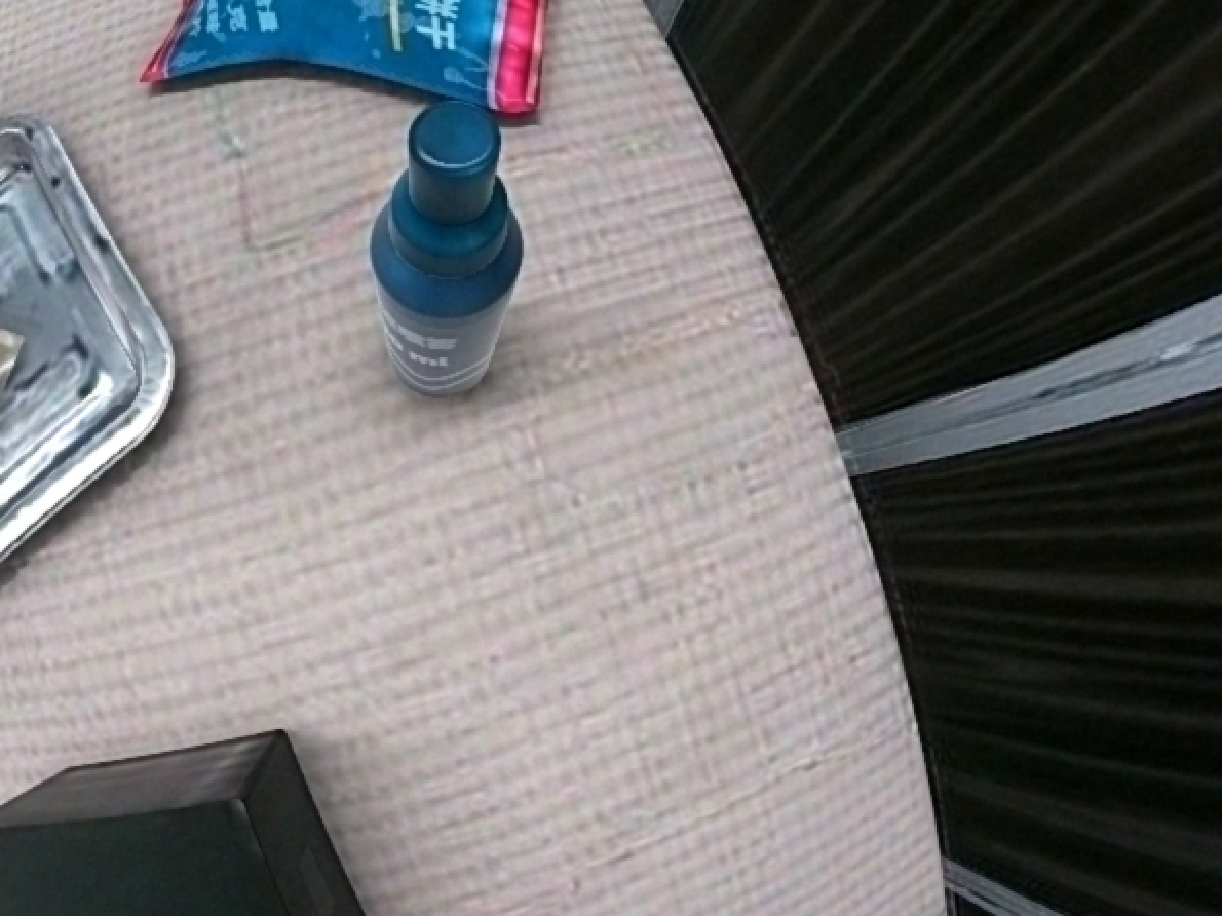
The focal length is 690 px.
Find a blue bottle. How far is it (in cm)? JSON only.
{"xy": [448, 315], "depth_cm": 17.0}
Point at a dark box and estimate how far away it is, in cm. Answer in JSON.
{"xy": [222, 910], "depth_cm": 14.2}
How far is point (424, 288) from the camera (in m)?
0.164
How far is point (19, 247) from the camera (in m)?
0.255
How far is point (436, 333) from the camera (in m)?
0.184
